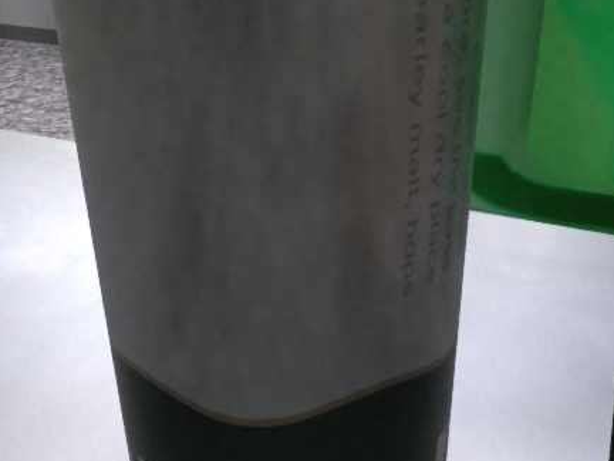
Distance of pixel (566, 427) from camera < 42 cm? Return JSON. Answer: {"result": true}
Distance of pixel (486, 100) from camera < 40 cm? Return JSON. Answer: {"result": false}
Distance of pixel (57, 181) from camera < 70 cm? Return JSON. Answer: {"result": true}
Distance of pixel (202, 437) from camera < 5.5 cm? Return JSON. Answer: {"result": false}
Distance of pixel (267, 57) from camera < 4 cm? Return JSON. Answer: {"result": false}
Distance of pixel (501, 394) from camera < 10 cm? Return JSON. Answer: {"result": false}
